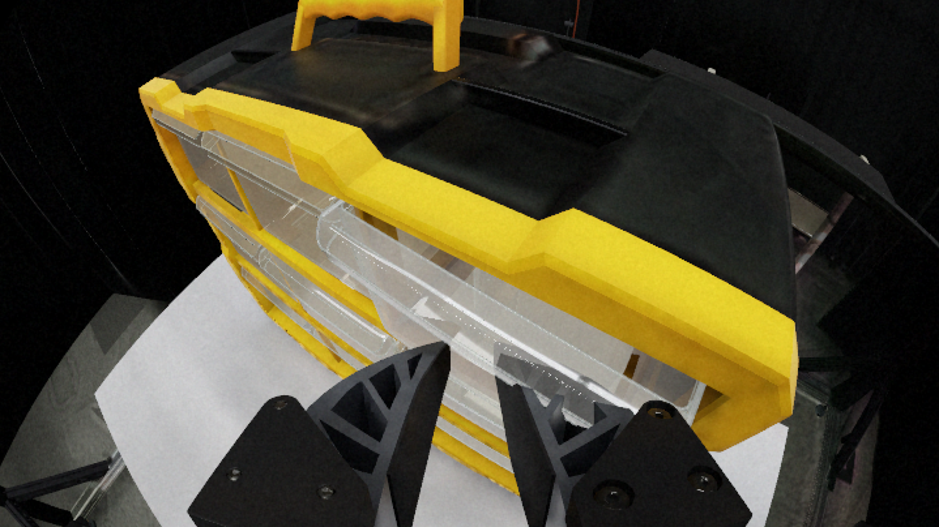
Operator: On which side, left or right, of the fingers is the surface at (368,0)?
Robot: Left
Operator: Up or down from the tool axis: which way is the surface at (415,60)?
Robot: Up
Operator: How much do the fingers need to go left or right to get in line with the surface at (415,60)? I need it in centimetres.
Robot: Left by 2.3cm
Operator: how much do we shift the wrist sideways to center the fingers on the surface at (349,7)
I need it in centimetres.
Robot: Left by 5.6cm
